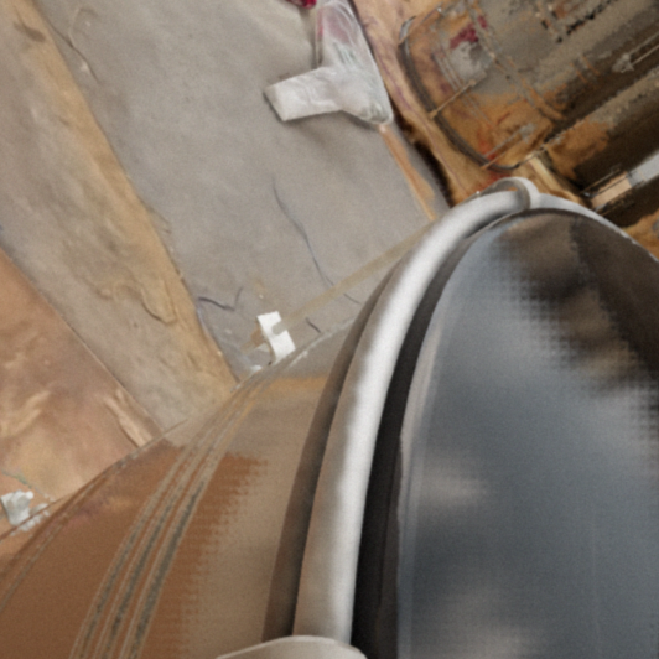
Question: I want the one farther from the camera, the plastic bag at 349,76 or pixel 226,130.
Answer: the plastic bag at 349,76

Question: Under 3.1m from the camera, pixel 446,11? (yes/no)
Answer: yes

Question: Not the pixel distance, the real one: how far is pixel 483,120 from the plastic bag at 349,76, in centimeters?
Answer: 37.6cm

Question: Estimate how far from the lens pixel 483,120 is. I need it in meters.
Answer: 1.464m

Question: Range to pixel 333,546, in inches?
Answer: 3.9in

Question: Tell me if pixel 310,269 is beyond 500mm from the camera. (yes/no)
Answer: yes

